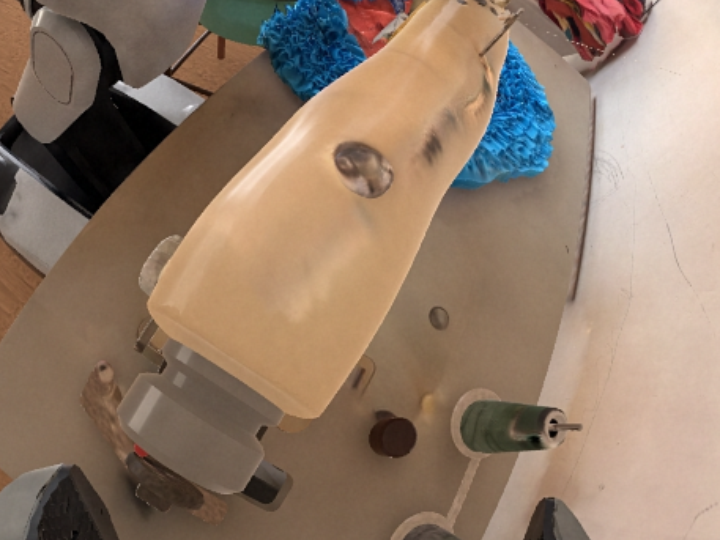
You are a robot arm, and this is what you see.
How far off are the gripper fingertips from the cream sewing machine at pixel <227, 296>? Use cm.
8.9 cm in a straight line.

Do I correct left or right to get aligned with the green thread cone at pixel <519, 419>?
Should be right.

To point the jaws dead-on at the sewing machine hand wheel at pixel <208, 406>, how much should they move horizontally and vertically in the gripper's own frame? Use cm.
Move 4.8 cm left and 2.0 cm down.

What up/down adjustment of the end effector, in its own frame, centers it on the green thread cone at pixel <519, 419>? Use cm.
It's 12.6 cm down in the gripper's frame.

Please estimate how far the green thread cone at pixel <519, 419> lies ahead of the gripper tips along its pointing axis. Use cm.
Something like 19.0 cm.

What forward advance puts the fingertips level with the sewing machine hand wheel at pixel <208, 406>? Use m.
Roughly 0.071 m ahead of the tips.

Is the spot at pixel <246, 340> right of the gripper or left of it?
Going by the photo, left.

